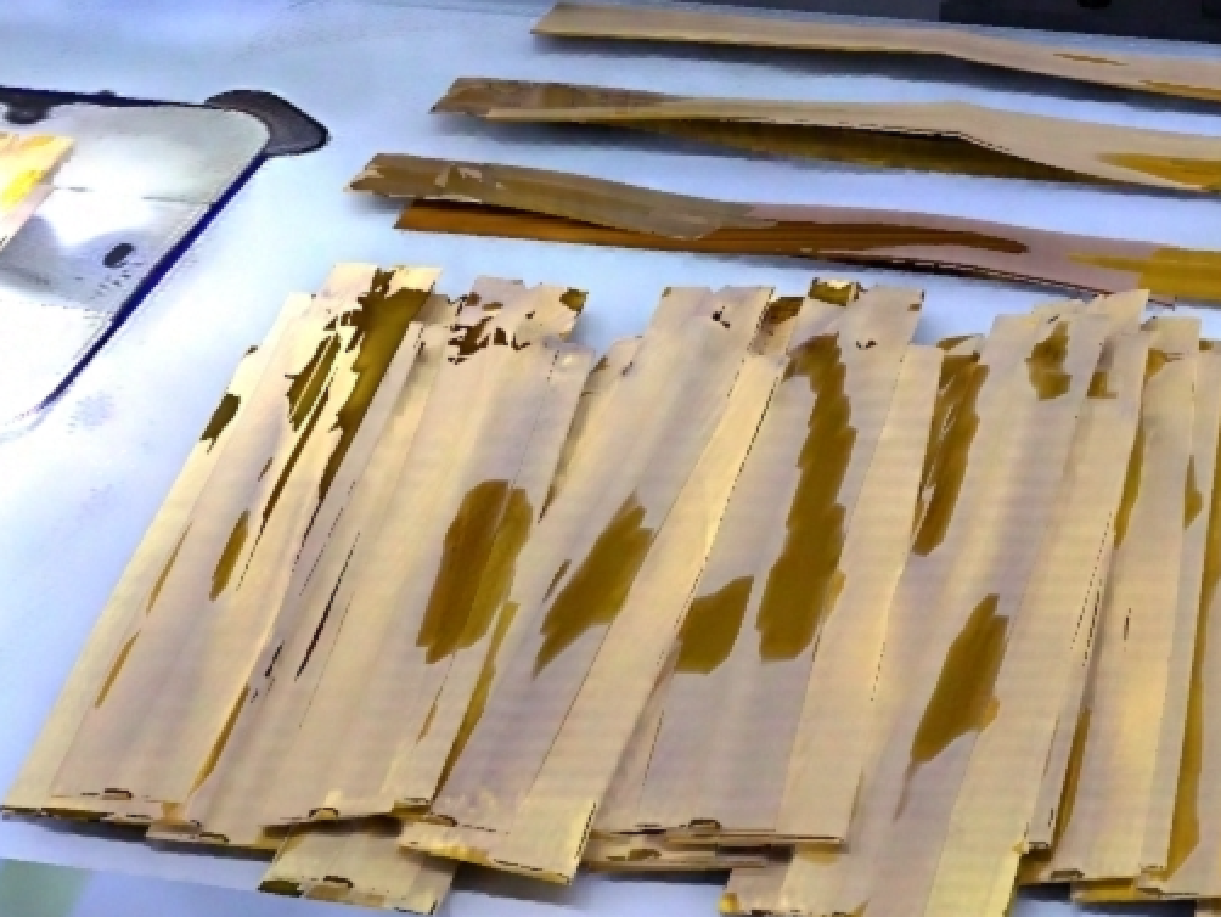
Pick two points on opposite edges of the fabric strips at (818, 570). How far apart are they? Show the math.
Real span ≈ 3.8 cm
Edges: (713, 547), (894, 588)
Span in pixels = √((894 - 713)² + (588 - 547)²) = 186 px
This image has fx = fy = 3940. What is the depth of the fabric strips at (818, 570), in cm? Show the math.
Depth = focal length × real span / span in pixels = 3940 × 3.8 / 186 = 80.5 cm
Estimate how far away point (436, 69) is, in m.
1.02
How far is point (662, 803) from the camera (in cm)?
69.5
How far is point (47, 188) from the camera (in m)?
0.96
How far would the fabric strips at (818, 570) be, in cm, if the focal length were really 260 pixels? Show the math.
Depth = focal length × real span / span in pixels = 260 × 3.8 / 186 = 5.3 cm
